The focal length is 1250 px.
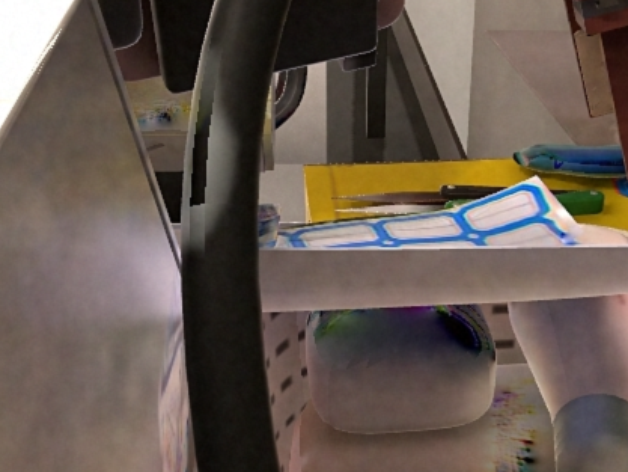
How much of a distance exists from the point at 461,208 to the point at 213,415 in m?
0.23

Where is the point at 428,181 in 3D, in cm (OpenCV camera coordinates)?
(5.4, -2.6, 59.1)

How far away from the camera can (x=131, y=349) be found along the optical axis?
0.23 meters

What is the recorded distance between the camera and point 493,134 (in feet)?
6.90

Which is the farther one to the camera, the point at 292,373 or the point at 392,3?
the point at 292,373

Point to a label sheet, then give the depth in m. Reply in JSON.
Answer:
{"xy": [508, 260], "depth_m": 0.267}

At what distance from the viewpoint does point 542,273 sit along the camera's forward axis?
10.87 inches

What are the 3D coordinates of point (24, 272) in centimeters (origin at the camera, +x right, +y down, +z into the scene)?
(-3.3, 0.4, 14.7)

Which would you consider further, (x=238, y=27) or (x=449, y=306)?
(x=449, y=306)

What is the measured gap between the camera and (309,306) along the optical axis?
12.38 inches

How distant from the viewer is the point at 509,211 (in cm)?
41.8

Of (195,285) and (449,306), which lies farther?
(449,306)

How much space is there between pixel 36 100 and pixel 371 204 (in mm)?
422

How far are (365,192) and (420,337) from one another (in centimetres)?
20.1

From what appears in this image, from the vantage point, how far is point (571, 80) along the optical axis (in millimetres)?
1281

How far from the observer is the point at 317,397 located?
39.3 cm

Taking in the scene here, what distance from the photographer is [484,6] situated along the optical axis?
214.7cm
